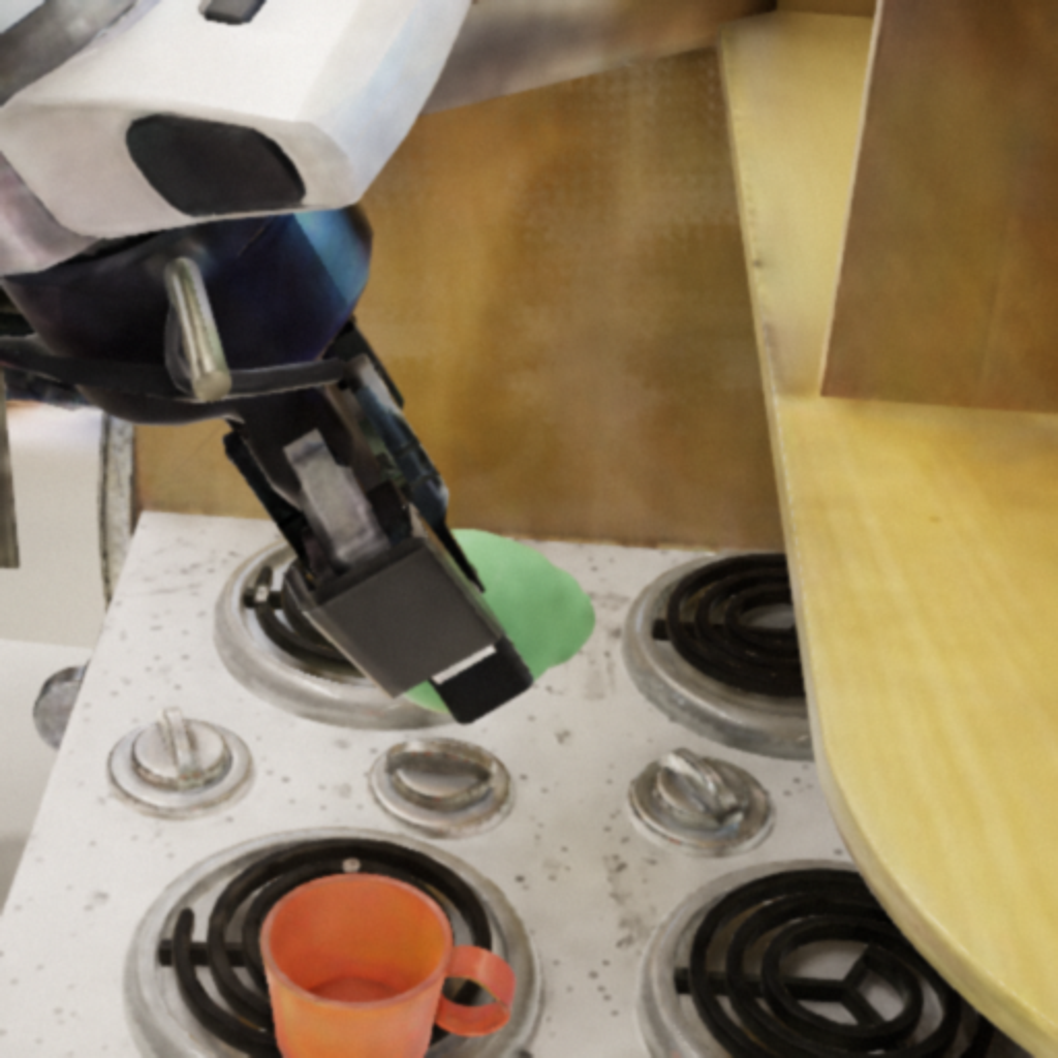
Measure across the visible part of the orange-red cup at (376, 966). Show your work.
Actual size ≈ 7.3 cm
Endpoints: (264, 966), (507, 966)
Size in pixels = 507 - 264 = 243 px
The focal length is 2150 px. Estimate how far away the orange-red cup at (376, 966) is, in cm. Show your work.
Depth = focal length × actual size / size in pixels = 2150 × 7.3 / 243 = 64.6 cm
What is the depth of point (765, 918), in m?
0.714
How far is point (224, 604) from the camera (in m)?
0.861
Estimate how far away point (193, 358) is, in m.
0.399
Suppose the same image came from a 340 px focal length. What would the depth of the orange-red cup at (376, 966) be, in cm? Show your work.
Depth = focal length × actual size / size in pixels = 340 × 7.3 / 243 = 10.2 cm
